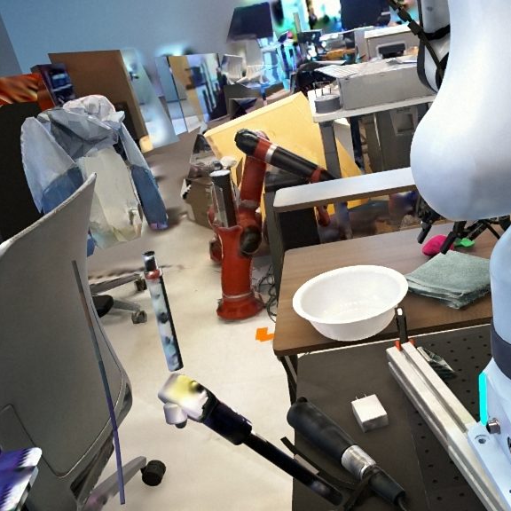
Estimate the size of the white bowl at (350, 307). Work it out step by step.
Actual size ≈ 19.5 cm
Opposite edges: (292, 302), (399, 302)
Size in the image = 399 - 292 = 107 px
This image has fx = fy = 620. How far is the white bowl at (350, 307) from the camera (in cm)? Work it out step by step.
Depth = focal length × actual size / size in the image = 620 × 19.5 / 107 = 113.0 cm
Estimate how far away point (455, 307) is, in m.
1.147
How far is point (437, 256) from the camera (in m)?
1.305
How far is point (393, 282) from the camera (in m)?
1.158
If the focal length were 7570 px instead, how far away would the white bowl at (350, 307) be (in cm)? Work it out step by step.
Depth = focal length × actual size / size in the image = 7570 × 19.5 / 107 = 1379.6 cm
